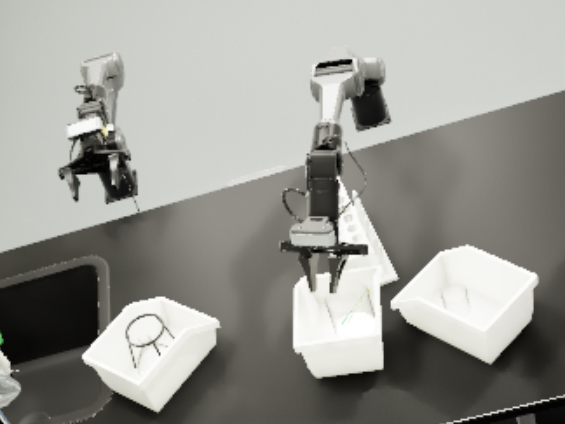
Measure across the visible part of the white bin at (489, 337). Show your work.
Physical size ≈ 22.1 cm
Edges: (419, 272), (526, 325)
Size in the image = sqrt((526 - 419)^2 + (325 - 272)^2) = 119 px
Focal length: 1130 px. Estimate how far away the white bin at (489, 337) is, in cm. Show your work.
Distance from the camera = focal length * physical size / size in the image = 1130 * 22.1 / 119 = 209.9 cm
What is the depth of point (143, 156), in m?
3.920
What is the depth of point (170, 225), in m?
2.536
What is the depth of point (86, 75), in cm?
272.0
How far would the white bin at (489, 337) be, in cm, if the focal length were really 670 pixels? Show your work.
Distance from the camera = focal length * physical size / size in the image = 670 * 22.1 / 119 = 124.4 cm
